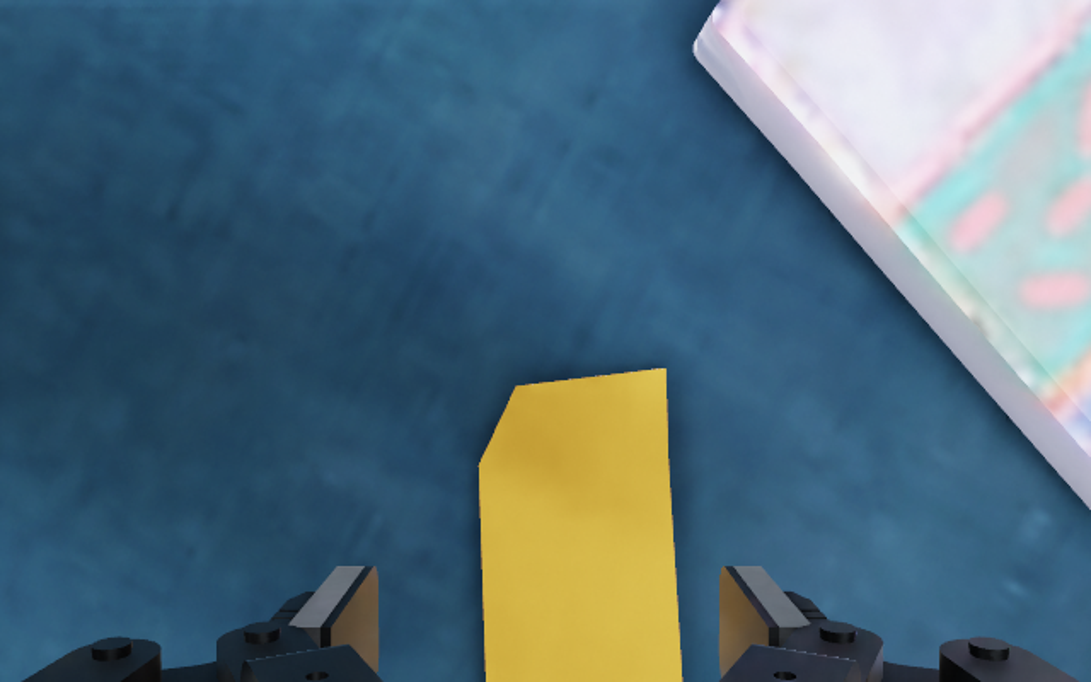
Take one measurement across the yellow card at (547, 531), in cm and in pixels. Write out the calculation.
True size ≈ 4.9 cm
Opposite edges: (480, 535), (671, 525)
Size in the image = √((671 - 480)² + (535 - 525)²) = 191 px
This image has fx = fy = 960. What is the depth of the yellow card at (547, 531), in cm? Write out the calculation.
Distance from the camera = focal length × true size / size in the image = 960 × 4.9 / 191 = 24.6 cm
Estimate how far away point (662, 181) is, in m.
0.25
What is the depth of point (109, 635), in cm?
24.8
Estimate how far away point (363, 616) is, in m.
0.16
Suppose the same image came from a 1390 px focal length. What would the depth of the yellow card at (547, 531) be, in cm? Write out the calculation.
Distance from the camera = focal length × true size / size in the image = 1390 × 4.9 / 191 = 35.7 cm
